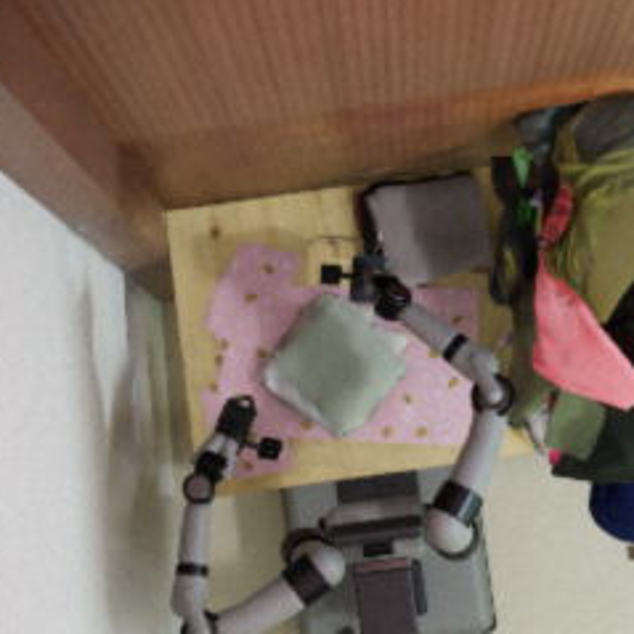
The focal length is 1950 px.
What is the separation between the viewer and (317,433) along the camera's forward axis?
4226mm

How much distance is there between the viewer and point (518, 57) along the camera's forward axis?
3.380 m

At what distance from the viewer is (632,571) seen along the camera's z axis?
4.909 metres

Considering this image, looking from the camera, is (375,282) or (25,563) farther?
(375,282)

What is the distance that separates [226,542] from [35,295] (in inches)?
70.07

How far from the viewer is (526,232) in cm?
401.8

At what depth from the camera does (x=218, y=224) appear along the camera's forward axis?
14.068 feet

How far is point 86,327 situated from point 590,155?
1.042 meters

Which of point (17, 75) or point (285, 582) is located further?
point (285, 582)

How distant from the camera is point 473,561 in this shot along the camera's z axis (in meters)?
4.727

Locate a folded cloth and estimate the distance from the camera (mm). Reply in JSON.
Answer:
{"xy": [324, 364], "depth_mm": 4181}

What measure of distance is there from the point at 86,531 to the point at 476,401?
2.609 ft

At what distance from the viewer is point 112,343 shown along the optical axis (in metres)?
4.140

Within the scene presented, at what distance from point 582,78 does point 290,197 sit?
0.890 meters

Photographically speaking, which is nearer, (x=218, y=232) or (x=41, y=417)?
(x=41, y=417)

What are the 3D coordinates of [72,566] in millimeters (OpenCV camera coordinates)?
(-432, 442, 3441)

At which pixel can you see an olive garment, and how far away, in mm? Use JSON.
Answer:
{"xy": [632, 181], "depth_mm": 3816}

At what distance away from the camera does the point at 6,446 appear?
2966 millimetres

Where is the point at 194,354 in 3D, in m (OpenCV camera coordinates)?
(-0.267, 0.081, 4.261)
